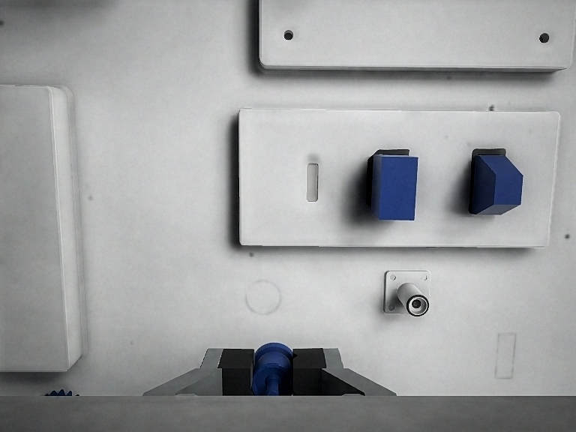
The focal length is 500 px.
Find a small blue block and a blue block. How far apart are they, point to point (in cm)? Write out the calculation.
Small blue block: at (502, 185), depth ≈ 16.5 cm
Blue block: at (391, 181), depth ≈ 16.5 cm
Gap in the image plane ≈ 3.7 cm
Depth gap = 16.5 - 16.5 = 0.0 cm
Total distance = √(gap in the image plane² + depth gap²) = √(3.7² + 0.0²) = 3.7 cm
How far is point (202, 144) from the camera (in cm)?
18.9
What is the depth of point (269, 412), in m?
0.10
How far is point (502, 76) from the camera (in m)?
0.19
